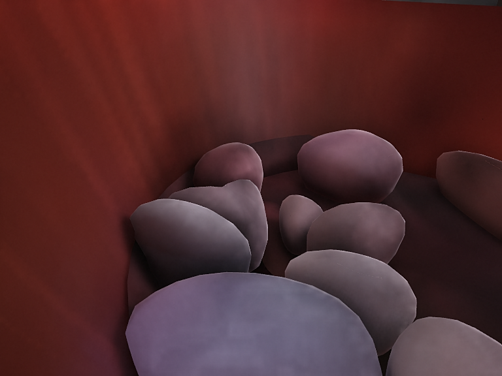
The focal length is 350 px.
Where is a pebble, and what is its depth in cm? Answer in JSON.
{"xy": [336, 169], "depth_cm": 15.5}
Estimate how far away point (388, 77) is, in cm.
19.6
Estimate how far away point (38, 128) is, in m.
0.079
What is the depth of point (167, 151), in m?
0.140
